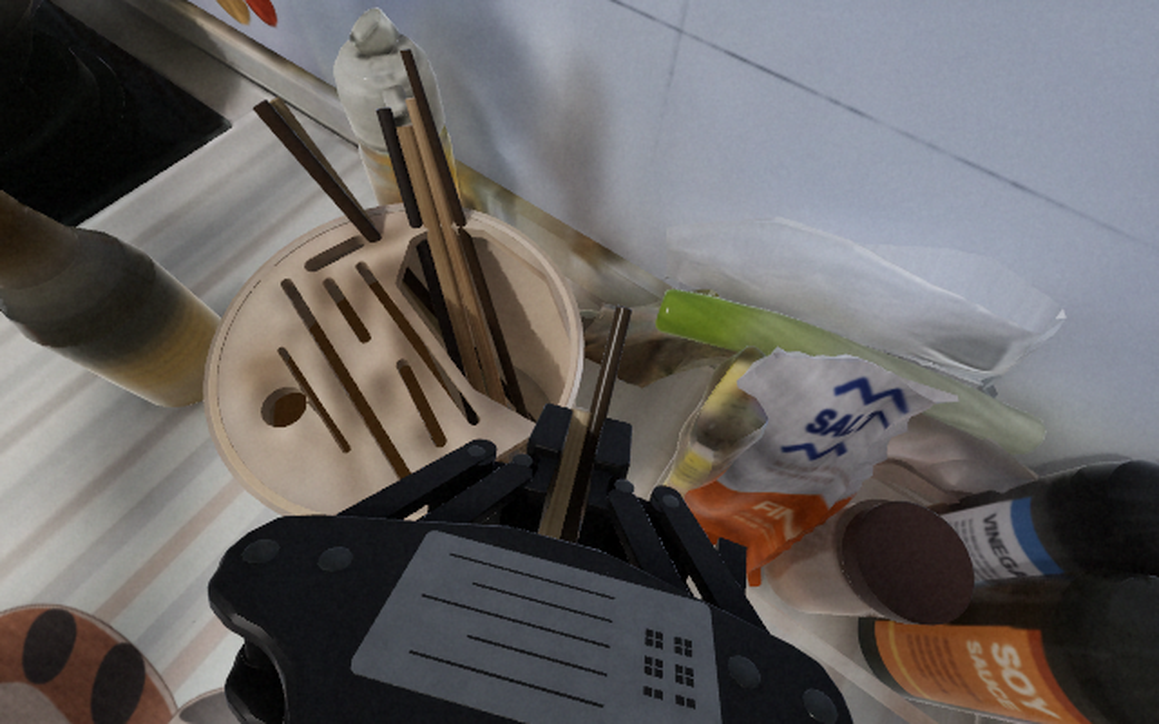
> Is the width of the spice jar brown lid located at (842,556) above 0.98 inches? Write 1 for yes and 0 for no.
1
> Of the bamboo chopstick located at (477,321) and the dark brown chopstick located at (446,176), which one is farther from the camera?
bamboo chopstick
